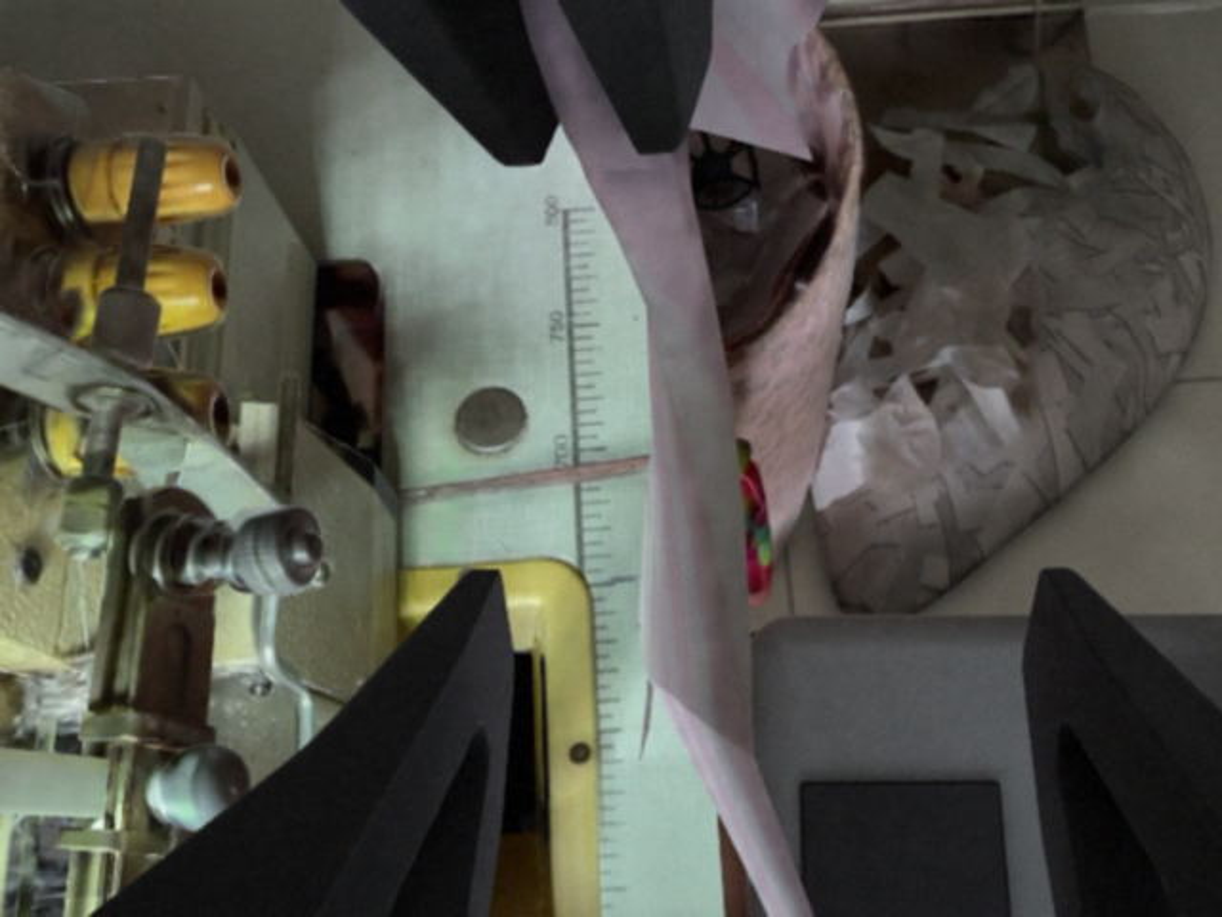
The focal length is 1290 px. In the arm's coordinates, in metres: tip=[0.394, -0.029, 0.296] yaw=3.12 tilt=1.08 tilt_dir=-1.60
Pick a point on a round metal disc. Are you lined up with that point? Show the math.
Round metal disc: pixel (485, 426)
Going straight down, the gripper lands at: (729, 876)
Error right in the picture ~ -0.087 m
Error up in the picture ~ 0.152 m
Picture right, in the arm's axes = (cos(yaw), sin(yaw)) = (cos(3.12), sin(3.12)) = (-1.000, 0.022)
Picture up, in the arm's axes = (-sin(yaw), cos(yaw)) = (-0.022, -1.000)
Move = error right * picture right + error up * picture up = -0.087 * (-1.000, 0.022) + 0.152 * (-0.022, -1.000) = (0.084, -0.154) m
New position = tip + move = (0.394, -0.029) + (0.084, -0.154) = (0.478, -0.183) m
Length of the move = sqrt(0.084**2 + (-0.154)**2) = 0.175 m
Lined up (within 0.02 m)? 0.175 >= 0.02, so no
